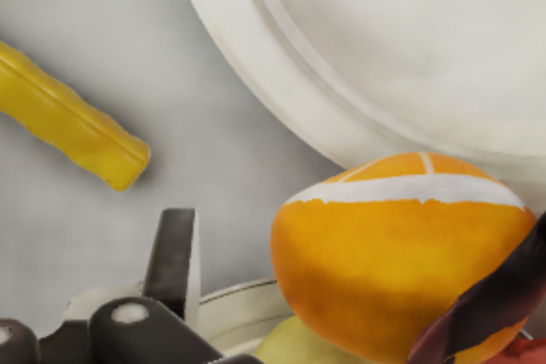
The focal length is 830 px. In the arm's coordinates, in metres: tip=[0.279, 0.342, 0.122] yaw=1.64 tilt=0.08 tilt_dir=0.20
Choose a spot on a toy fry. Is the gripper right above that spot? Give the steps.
Toy fry: pixel (78, 134)
Spot straight below the gripper: (371, 184)
Offset right in the image ≈ -0.068 m
Offset up in the image ≈ 0.008 m
Image right, in the arm's axes = (cos(yaw), sin(yaw)) = (cos(1.64), sin(1.64)) = (-0.069, 0.998)
Image up, in the arm's axes = (-sin(yaw), cos(yaw)) = (-0.998, -0.069)
Move = offset right * image right + offset up * image up = -0.068 * (-0.069, 0.998) + 0.008 * (-0.998, -0.069) = (-0.003, -0.068) m
New position = tip + move = (0.279, 0.342) + (-0.003, -0.068) = (0.276, 0.274) m
Length of the move = sqrt((-0.003)^2 + (-0.068)^2) = 0.068 m
Lined up (within 0.02 m)? 0.068 >= 0.02, so no
